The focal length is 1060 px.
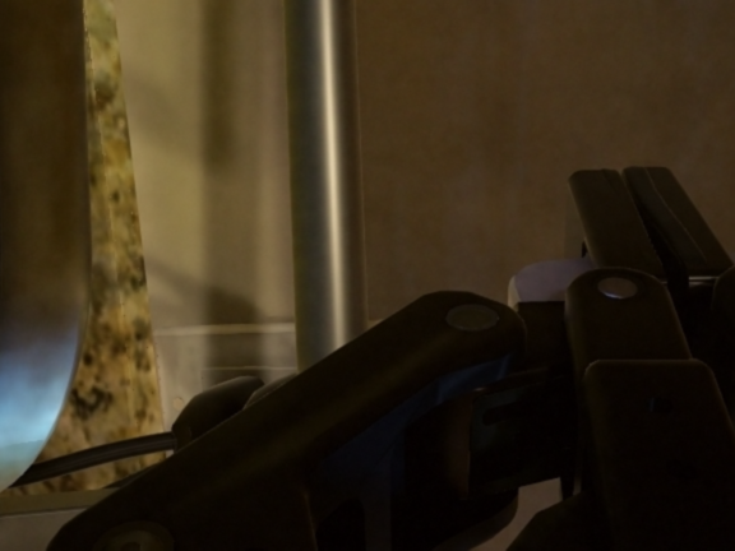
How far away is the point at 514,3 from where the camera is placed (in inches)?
15.12

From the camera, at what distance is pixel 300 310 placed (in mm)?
280

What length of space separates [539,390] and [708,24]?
0.274 m

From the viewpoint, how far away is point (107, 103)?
459 millimetres

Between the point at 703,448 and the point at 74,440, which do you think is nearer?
the point at 703,448

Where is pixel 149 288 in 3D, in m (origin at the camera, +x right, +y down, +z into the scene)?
(-0.098, 0.006, 0.477)

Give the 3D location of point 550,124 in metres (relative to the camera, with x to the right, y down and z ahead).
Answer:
(0.066, -0.055, 0.383)

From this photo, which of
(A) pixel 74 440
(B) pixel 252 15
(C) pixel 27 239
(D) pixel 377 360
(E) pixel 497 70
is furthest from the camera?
(A) pixel 74 440

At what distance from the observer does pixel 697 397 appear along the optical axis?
9.3cm

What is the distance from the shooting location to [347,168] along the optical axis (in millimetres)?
278

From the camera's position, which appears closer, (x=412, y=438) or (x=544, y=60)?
(x=412, y=438)

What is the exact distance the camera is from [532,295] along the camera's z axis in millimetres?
131

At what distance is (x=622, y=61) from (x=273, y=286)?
169 mm

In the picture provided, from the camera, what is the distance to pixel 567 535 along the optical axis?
0.089 metres

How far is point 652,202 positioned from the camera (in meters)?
0.147

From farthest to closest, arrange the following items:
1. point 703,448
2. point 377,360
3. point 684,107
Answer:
point 684,107
point 377,360
point 703,448

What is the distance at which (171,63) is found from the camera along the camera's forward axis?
457mm

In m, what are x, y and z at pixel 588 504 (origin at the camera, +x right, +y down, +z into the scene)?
(0.019, 0.020, 0.092)

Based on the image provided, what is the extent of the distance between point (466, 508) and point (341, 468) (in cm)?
2.9

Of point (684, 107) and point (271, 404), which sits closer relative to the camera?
point (271, 404)

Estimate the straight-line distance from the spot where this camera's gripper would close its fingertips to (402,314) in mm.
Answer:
61

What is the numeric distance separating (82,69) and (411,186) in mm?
253

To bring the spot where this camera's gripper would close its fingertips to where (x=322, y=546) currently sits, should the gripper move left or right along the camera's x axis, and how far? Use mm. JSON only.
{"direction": "left", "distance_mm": 43}

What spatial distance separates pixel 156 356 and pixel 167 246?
4.9cm

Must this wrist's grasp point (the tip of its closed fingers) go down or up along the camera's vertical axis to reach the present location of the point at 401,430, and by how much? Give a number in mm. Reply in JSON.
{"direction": "down", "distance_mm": 23}

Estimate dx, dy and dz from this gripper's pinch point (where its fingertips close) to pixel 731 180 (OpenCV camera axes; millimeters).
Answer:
(84, -24, 191)

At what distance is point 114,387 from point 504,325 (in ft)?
1.235
